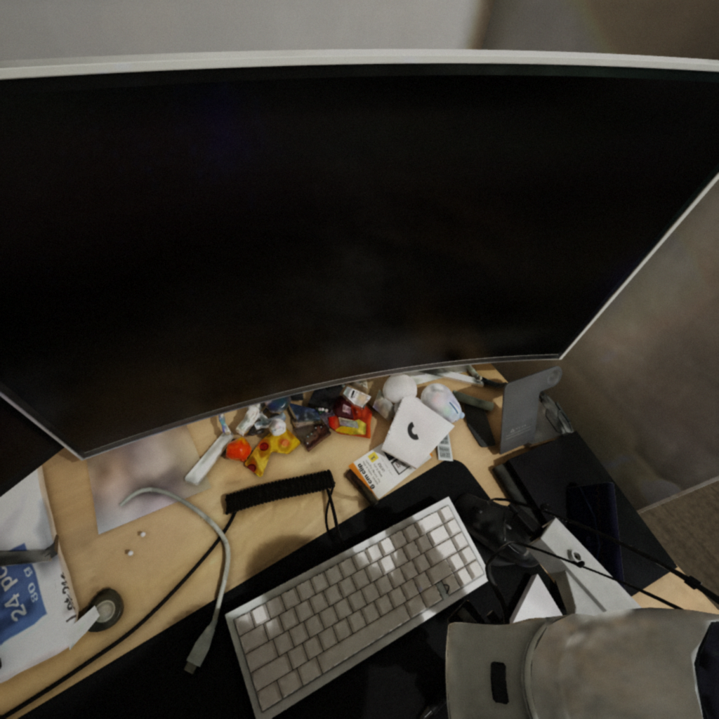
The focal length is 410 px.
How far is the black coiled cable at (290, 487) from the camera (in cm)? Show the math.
Real span ≈ 15.1 cm
Endpoints: (226, 503), (332, 477)
Span in the image = √((332 − 226)² + (503 − 477)²) = 109 px
Depth = focal length × real span / span in the image = 410 × 15.1 / 109 = 56.8 cm
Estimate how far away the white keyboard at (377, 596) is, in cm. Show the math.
Real span ≈ 31.6 cm
Endpoints: (241, 670), (474, 545)
Span in the image = √((474 − 241)² + (670 − 545)²) = 264 px
Depth = focal length × real span / span in the image = 410 × 31.6 / 264 = 49.1 cm
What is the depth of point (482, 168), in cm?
36.5
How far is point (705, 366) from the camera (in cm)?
56.8
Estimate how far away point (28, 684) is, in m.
0.456
